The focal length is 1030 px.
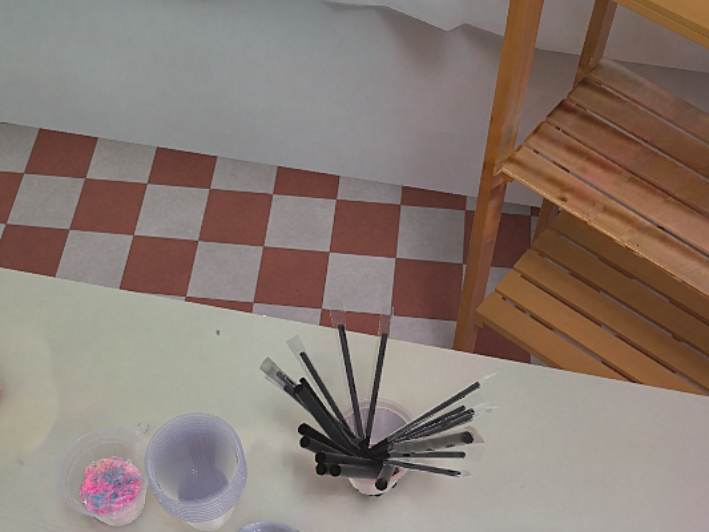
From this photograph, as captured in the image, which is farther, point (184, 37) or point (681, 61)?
point (184, 37)

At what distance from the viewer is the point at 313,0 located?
1891 millimetres

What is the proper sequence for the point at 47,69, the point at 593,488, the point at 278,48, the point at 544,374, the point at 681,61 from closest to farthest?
the point at 593,488 < the point at 544,374 < the point at 681,61 < the point at 278,48 < the point at 47,69

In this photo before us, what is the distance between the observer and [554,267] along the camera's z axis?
5.713 ft

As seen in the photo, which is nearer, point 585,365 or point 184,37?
point 585,365

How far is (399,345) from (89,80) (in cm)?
126.1

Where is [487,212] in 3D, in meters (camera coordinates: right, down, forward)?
(0.188, -0.076, 1.459)

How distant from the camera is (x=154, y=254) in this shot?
7.158 feet

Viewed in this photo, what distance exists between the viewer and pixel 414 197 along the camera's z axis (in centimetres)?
227.3

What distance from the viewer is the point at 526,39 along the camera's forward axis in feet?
3.937

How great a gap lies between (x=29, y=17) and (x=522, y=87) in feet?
3.967

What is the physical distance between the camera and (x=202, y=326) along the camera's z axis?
1.233 m

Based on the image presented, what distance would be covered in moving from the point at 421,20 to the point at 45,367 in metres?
1.011

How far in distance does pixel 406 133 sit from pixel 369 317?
391 mm

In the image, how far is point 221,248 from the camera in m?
2.193

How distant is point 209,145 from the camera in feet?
7.568

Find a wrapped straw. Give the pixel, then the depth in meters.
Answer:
[339,319], 1.040 meters

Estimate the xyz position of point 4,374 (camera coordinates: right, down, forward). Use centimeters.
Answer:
(-41.0, 12.7, 119.4)

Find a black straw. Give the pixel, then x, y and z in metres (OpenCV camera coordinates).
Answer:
(317,415), at (-0.037, 0.150, 1.025)
